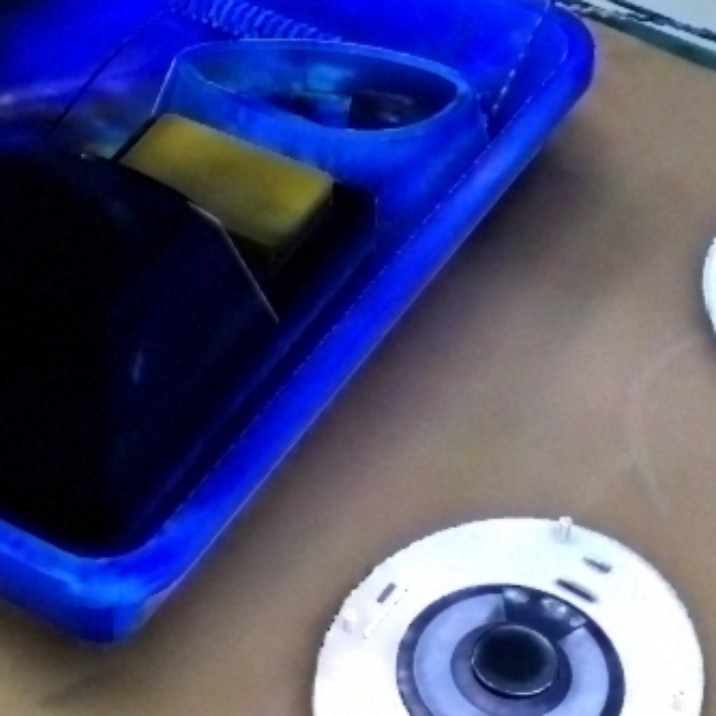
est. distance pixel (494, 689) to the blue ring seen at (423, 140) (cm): 15.2
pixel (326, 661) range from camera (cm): 48.3
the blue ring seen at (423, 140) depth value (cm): 57.0
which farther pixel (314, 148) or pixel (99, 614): pixel (314, 148)
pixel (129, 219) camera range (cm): 47.4
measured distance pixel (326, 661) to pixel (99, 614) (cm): 4.8
